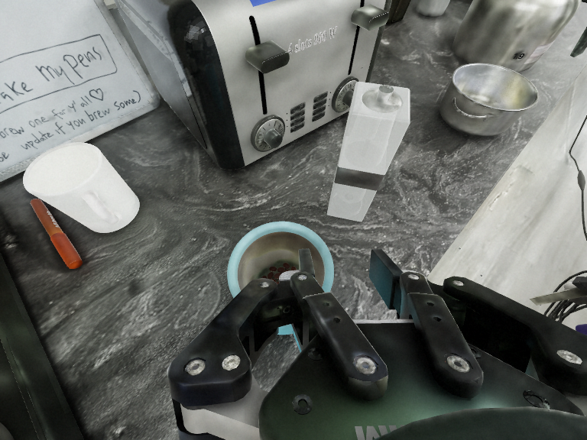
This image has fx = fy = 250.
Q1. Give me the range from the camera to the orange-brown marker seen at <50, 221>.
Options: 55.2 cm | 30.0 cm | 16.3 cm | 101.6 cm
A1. 30.0 cm

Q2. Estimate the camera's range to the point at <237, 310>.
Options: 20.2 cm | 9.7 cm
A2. 9.7 cm

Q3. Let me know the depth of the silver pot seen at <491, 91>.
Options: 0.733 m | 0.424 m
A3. 0.424 m

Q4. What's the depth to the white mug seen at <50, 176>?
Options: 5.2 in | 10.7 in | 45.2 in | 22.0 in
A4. 10.7 in

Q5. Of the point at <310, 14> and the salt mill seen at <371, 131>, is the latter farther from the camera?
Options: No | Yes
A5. No

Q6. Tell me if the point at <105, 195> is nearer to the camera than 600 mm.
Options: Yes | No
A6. Yes

